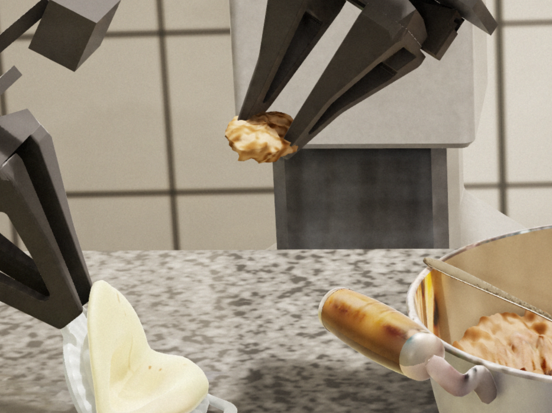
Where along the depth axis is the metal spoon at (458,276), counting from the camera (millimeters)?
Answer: I'd say 1018mm.
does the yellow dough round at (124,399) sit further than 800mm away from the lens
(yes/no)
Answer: yes
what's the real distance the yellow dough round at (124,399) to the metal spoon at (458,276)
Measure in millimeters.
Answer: Just about 170mm.
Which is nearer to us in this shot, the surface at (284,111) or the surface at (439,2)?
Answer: That would be the surface at (439,2).
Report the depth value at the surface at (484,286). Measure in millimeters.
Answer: The surface at (484,286) sits about 1014mm away.
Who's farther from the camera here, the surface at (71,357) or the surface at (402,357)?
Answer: The surface at (71,357), I'd say.
